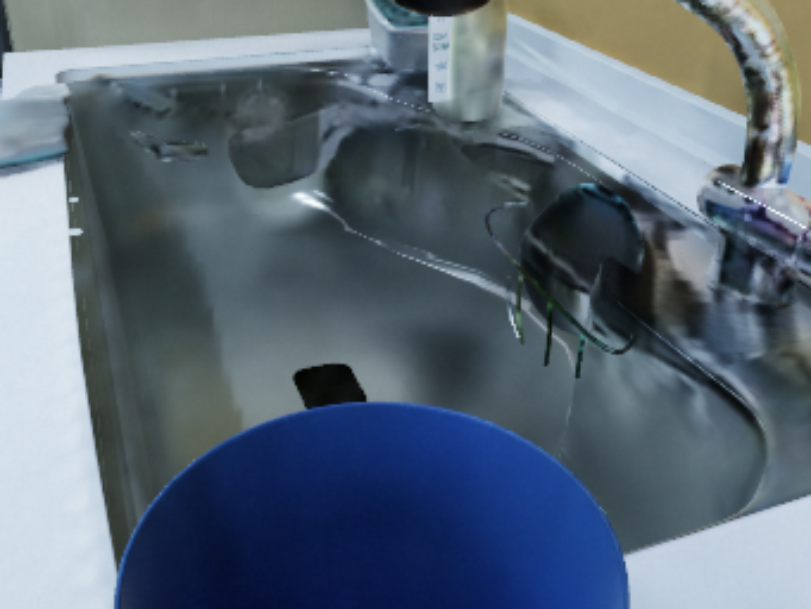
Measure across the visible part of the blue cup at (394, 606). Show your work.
Physical size ≈ 8.8 cm
Opposite edges: (114, 606), (629, 606)
Size in pixels = 629 - 114 = 515 px
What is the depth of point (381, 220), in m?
1.069
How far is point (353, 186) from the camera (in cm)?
110.6
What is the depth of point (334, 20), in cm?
120.8
